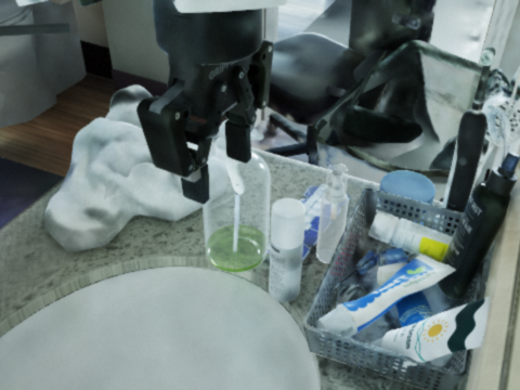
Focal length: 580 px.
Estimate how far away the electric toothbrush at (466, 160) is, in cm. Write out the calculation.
Real size ~ 2.9 cm
Opposite edges: (452, 158), (478, 163)
Apparent size = sqrt((478 - 452)**2 + (163 - 158)**2) = 26 px
Distance = focal length * real size / apparent size = 580 * 2.9 / 26 = 64.7 cm
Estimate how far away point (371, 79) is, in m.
1.505
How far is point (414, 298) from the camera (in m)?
0.612
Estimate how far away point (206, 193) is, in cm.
46.4
